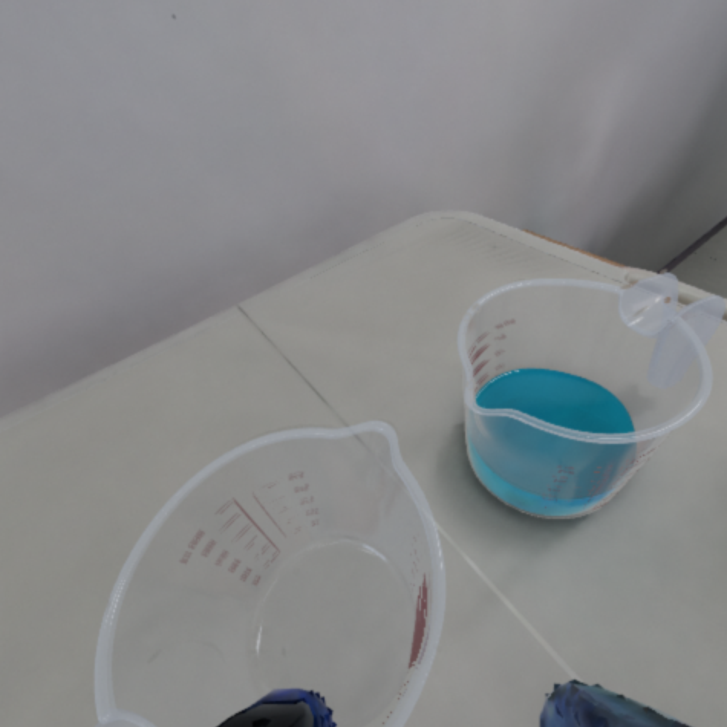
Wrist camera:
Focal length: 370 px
The gripper is lined up with the beaker at pixel (609, 352) once it moves 4 inches to the right and 3 inches up.
Centering the tool tip on the spot at (80, 467) calls for a sideways translation of 8 inches to the left.
Compared with the jaws, the spot at (438, 319) is off to the right.
The camera is separated from the beaker at pixel (609, 352) by 7 inches.
The gripper's remaining advance to be level with the spot at (438, 319) is 9 inches.
Measured against the claw, the spot at (594, 603) lies right.
In camera coordinates, the spot at (594, 603) has a depth of 6 inches.
